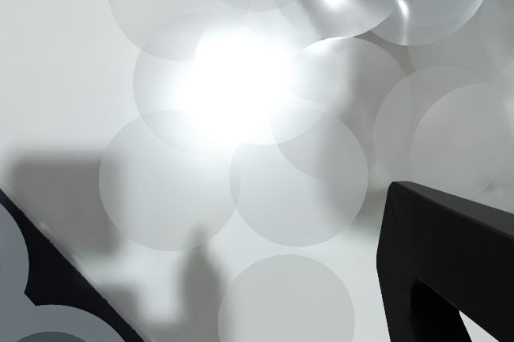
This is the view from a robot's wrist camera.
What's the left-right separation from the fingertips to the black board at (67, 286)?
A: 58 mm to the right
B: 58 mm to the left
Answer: B
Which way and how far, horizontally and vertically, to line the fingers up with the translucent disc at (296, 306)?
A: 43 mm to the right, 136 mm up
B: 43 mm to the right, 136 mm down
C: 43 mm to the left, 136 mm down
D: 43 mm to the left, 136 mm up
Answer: B
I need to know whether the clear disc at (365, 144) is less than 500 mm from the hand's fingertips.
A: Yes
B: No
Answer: A
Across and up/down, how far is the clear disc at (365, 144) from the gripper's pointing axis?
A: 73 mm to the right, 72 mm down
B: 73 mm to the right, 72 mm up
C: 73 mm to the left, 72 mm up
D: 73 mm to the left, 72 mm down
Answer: A
